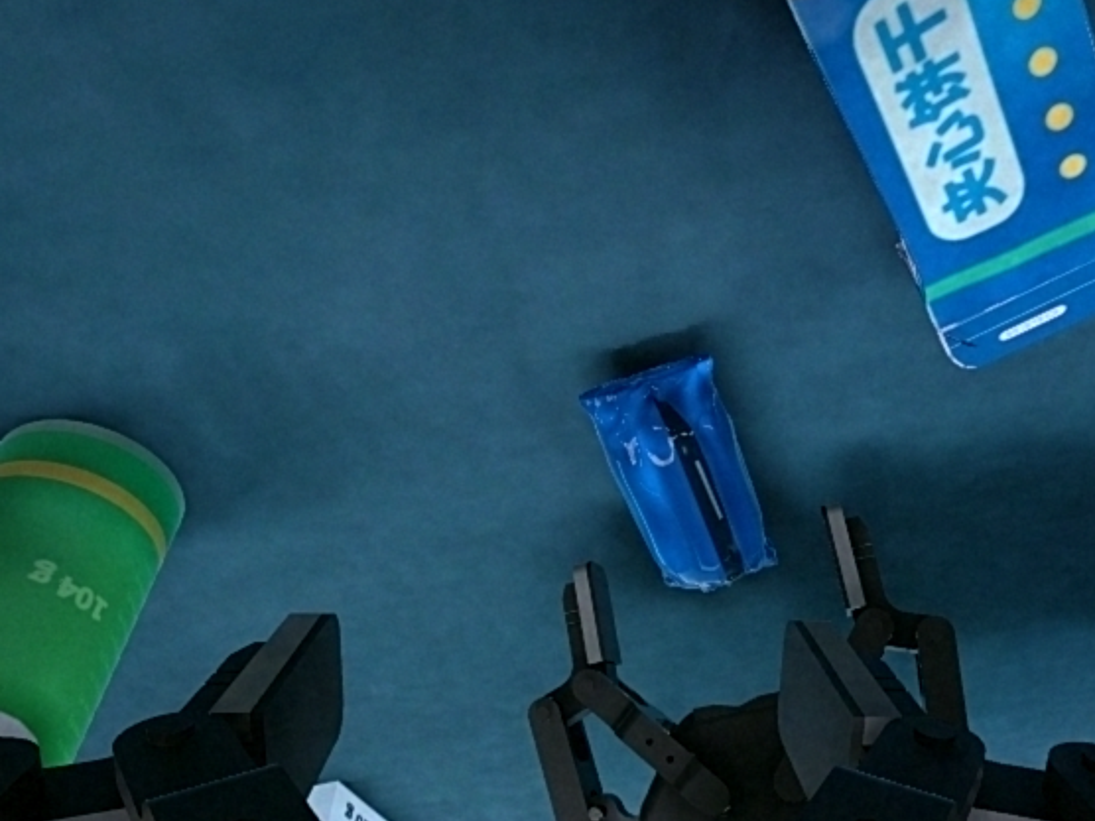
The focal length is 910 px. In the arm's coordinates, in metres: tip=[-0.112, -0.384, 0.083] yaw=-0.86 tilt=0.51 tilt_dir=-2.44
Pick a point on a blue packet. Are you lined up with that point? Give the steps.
Blue packet: pixel (678, 479)
Going straight down, the gripper lands at: (576, 214)
Offset right in the image ≈ 0.035 m
Offset up in the image ≈ -0.067 m
Image right, in the arm's axes = (cos(yaw), sin(yaw)) = (cos(-0.86), sin(-0.86)) = (0.652, -0.758)
Image up, in the arm's axes = (-sin(yaw), cos(yaw)) = (0.758, 0.652)
Move = offset right × image right + offset up × image up = 0.035 × (0.652, -0.758) + (-0.067) × (0.758, 0.652) = (-0.028, -0.070) m
New position = tip + move = (-0.112, -0.384) + (-0.028, -0.070) = (-0.140, -0.454) m
Length of the move = √((-0.028)² + (-0.070)²) = 0.075 m
Lined up (within 0.02 m)? 0.075 ≥ 0.02, so no
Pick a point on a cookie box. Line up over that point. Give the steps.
Cookie box: pixel (1038, 251)
Going straight down, the gripper lands at: (576, 214)
Offset right in the image ≈ 0.117 m
Offset up in the image ≈ 0.021 m (as if seen from straight overhead; perspective puts the point's pixel below the landing spot)
Image right, in the arm's axes = (cos(yaw), sin(yaw)) = (cos(-0.86), sin(-0.86)) = (0.652, -0.758)
Image up, in the arm's axes = (-sin(yaw), cos(yaw)) = (0.758, 0.652)
Move = offset right × image right + offset up × image up = 0.117 × (0.652, -0.758) + 0.021 × (0.758, 0.652) = (0.092, -0.075) m
New position = tip + move = (-0.112, -0.384) + (0.092, -0.075) = (-0.020, -0.459) m
Length of the move = √(0.092² + (-0.075)²) = 0.119 m
Lined up already (within 0.02 m)? 0.119 ≥ 0.02, so no
